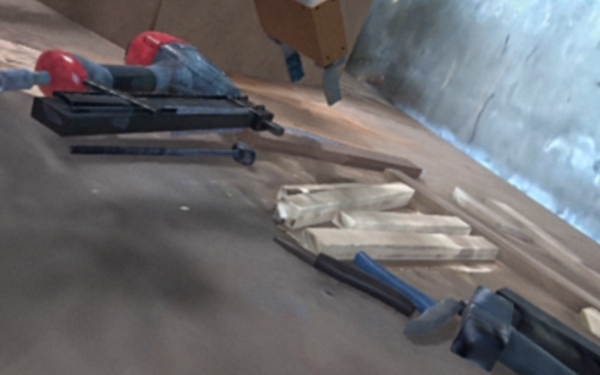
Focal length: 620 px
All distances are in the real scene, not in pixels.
- the point at (320, 46) distance from the point at (322, 153): 206 mm
- 3D dist the point at (193, 41) to the point at (303, 3): 509 mm
- the point at (303, 3) vs the point at (232, 56) closest: the point at (303, 3)
- lens-to-point at (571, 292) distance: 802 mm
- nearer to lens (the point at (320, 46) / the point at (322, 153)): the point at (320, 46)
- Euclidean distance the point at (107, 120) to the point at (571, 292): 617 mm
- the point at (193, 41) distance from lens: 1265 mm
- distance from camera to the point at (107, 120): 660 mm
